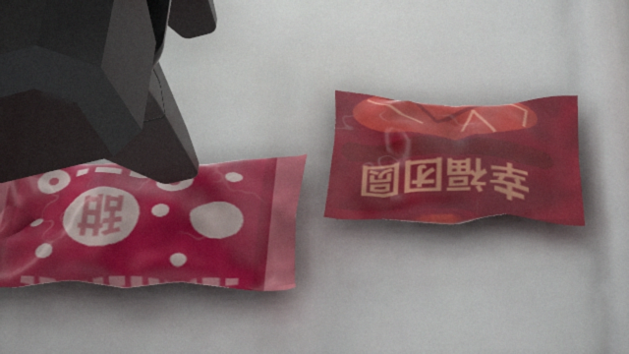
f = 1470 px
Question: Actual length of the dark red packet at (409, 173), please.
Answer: About 71 mm, I think.

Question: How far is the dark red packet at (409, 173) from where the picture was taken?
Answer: Depth: 417 mm.

